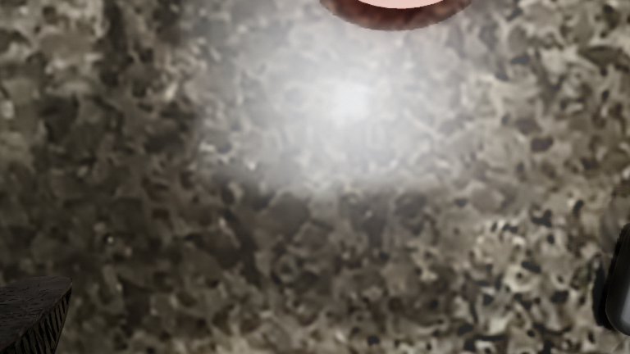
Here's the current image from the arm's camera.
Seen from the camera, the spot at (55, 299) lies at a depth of 6.5 inches.
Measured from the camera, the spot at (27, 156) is 11.1 inches away.
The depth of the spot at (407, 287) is 10.8 inches.
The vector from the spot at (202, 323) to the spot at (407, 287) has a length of 3.4 inches.
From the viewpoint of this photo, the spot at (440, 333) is 10.8 inches away.
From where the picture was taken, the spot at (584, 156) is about 10.6 inches away.
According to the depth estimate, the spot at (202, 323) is 11.0 inches from the camera.
